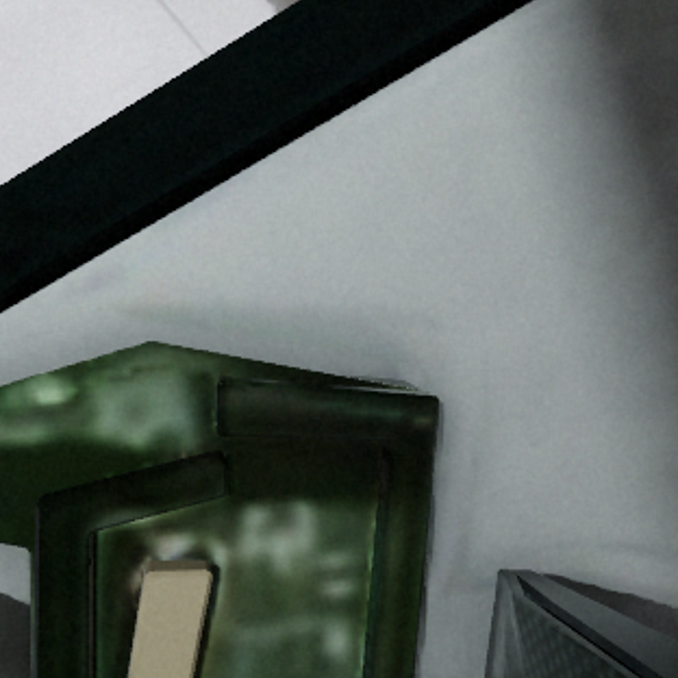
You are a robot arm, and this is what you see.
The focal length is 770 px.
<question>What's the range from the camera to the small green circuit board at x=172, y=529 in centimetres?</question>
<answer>6.6</answer>
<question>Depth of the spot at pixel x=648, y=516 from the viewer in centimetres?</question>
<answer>8.6</answer>
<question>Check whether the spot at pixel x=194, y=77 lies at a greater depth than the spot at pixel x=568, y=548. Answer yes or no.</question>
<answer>no</answer>
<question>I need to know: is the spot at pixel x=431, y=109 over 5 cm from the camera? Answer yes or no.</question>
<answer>yes</answer>
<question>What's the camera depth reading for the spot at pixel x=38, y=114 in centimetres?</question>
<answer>70.8</answer>
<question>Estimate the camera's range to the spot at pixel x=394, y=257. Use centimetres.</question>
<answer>7.3</answer>
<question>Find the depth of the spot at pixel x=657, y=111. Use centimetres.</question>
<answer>7.2</answer>
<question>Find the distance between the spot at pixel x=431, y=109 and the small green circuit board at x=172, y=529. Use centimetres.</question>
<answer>4.3</answer>
